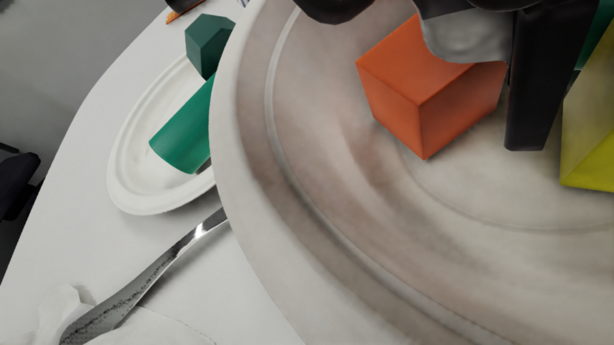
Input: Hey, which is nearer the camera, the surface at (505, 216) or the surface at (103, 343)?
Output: the surface at (505, 216)
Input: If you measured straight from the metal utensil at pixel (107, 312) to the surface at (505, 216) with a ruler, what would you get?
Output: I get 17.4 centimeters.
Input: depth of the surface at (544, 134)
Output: About 4.7 centimeters from the camera.
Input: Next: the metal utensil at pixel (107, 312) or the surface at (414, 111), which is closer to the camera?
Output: The surface at (414, 111), it seems.
